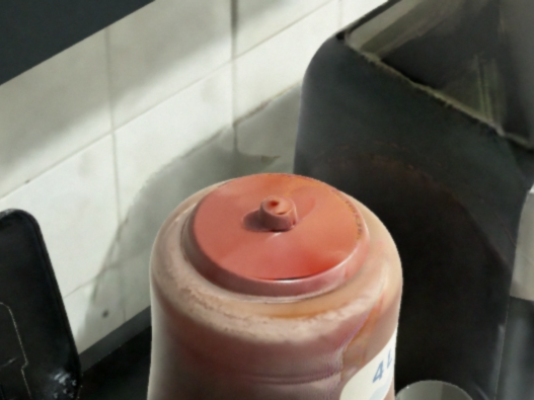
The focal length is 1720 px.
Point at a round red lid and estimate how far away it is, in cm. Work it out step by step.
Pixel: (259, 230)
Endpoints: (182, 236), (369, 236)
Apparent size = 369 - 182 = 187 px
True size ≈ 14.2 cm
Depth = focal length × true size / apparent size = 1720 × 14.2 / 187 = 130.6 cm
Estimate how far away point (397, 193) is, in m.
1.53
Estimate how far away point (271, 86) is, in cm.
175.0
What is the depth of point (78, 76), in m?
1.52
